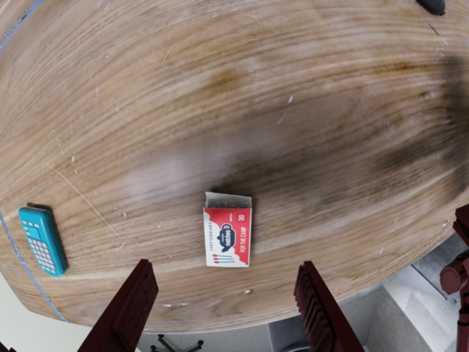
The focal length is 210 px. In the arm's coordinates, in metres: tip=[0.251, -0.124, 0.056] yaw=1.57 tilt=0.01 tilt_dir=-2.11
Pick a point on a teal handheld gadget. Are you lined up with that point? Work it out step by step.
Teal handheld gadget: at (38, 232)
Spot straight below the gripper: (228, 228)
Gap right in the picture ≈ -0.218 m
Gap up in the picture ≈ -0.024 m
Picture right, in the arm's axes = (cos(yaw), sin(yaw)) = (cos(1.57), sin(1.57)) = (0.001, 1.000)
Picture up, in the arm's axes = (-sin(yaw), cos(yaw)) = (-1.000, 0.001)
Move = gap right * picture right + gap up * picture up = -0.218 * (0.001, 1.000) + (-0.024) * (-1.000, 0.001) = (0.024, -0.218) m
Target = tip + move = (0.251, -0.124) + (0.024, -0.218) = (0.275, -0.342) m
Distance to move = sqrt(0.024^2 + (-0.218)^2) = 0.219 m
Lined up (within 0.02 m)? 0.219 >= 0.02, so no
